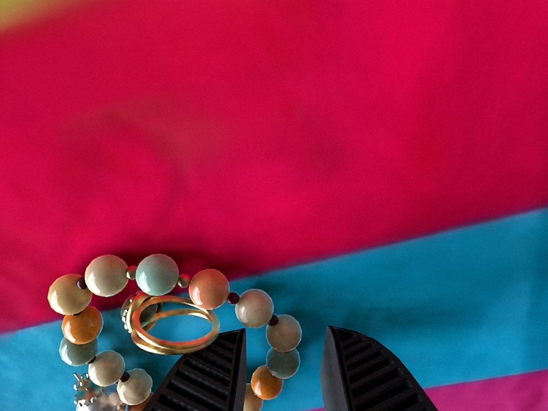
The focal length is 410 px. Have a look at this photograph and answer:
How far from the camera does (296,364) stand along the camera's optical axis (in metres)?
0.115

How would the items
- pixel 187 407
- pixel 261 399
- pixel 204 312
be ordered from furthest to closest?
pixel 261 399 > pixel 204 312 > pixel 187 407

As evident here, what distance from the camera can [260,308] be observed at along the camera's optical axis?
0.330 ft

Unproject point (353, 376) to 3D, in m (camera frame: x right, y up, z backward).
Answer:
(0.018, -0.038, -0.092)

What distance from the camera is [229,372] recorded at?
0.312 ft

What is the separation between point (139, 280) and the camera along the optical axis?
0.306ft

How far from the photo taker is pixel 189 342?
0.303ft

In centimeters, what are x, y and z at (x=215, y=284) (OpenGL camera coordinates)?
(-1.4, -1.8, -9.6)

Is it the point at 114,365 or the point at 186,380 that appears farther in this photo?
the point at 114,365

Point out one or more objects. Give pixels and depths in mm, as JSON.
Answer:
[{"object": "multicolour bead bracelet", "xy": [68, 287], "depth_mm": 96}, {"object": "gold ring", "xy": [142, 313], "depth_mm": 102}]

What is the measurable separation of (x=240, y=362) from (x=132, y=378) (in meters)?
0.043

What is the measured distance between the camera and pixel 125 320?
100 mm

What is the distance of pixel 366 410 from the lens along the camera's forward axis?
0.085m

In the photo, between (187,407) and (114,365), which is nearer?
(187,407)

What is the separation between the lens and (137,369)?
12.5 cm
